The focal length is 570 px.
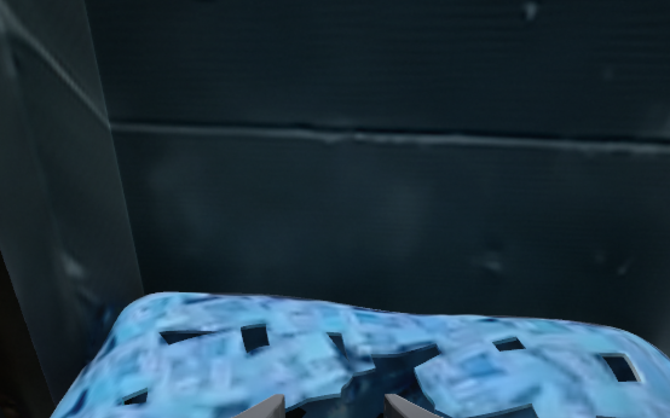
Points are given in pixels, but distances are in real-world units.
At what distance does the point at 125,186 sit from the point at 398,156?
11.1 cm

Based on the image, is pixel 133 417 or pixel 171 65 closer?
pixel 133 417

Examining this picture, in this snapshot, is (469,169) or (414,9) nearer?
(414,9)

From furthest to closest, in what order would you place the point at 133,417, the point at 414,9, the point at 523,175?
the point at 523,175 → the point at 414,9 → the point at 133,417

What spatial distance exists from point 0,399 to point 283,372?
0.212 m

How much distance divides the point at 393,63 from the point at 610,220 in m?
0.103

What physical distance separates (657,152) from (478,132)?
0.063 meters

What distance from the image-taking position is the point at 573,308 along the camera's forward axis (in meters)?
0.241

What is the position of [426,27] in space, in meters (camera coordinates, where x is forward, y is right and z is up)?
(0.191, 0.030, 0.060)

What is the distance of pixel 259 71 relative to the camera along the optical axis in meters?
0.204

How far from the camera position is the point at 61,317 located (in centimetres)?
20.6

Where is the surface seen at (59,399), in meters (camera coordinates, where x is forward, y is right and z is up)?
(0.229, -0.112, -0.077)

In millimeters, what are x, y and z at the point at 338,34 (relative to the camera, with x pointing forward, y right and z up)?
(195, 1, 59)

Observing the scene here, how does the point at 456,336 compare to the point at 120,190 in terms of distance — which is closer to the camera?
the point at 456,336

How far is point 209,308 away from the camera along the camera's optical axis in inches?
8.45

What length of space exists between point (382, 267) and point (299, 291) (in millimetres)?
39

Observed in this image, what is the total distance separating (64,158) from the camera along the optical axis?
0.190m

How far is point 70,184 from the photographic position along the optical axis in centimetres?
19.4

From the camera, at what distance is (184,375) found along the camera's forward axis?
7.25 inches

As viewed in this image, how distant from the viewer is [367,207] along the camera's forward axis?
22.7 cm

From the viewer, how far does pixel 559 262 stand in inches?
9.10

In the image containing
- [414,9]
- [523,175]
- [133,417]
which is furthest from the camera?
[523,175]

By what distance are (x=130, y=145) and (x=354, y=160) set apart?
0.088 m
